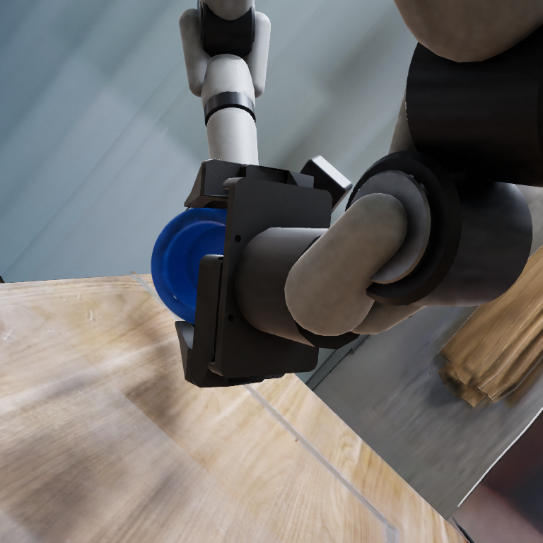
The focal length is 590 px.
Between the spot at pixel (318,382) and the spot at pixel (368,247), the one closer to the camera is the spot at pixel (368,247).
The depth at the spot at pixel (336,382) is 2.16 m.
Between the spot at pixel (443,92) and the spot at pixel (430,498), the one more in the foreground is the spot at pixel (443,92).
The spot at pixel (511,430) has a depth from the camera of 2.04 m.
Measured from the camera, the spot at pixel (468,353) is 1.95 m away.
